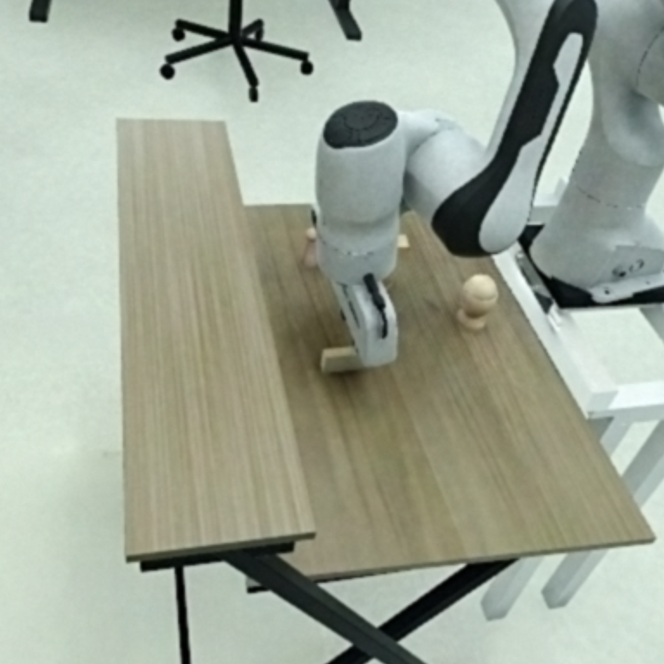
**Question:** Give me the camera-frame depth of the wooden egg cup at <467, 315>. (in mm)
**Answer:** 987 mm

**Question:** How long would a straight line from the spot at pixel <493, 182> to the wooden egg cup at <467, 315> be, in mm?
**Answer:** 362 mm

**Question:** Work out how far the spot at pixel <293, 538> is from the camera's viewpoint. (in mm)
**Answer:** 599 mm

